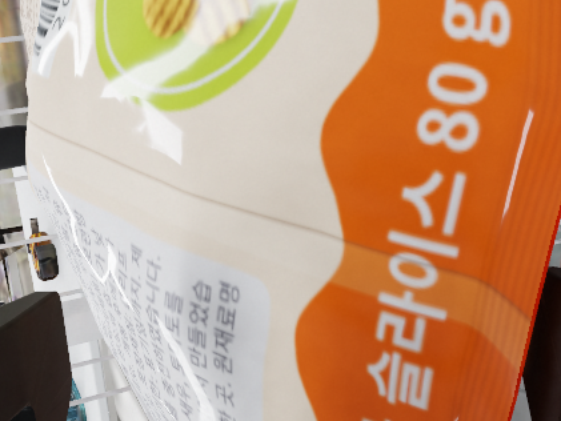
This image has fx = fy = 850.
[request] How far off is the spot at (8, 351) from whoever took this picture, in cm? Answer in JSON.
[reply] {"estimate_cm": 8.2}
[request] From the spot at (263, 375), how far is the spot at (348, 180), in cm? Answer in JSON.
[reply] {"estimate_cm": 3.3}
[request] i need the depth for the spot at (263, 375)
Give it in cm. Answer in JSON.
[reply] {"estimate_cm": 11.5}
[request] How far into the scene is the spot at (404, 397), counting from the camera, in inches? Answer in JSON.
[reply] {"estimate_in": 3.9}
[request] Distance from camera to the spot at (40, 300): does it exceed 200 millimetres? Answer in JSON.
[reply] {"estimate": false}
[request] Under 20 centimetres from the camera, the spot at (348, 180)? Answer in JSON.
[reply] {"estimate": true}
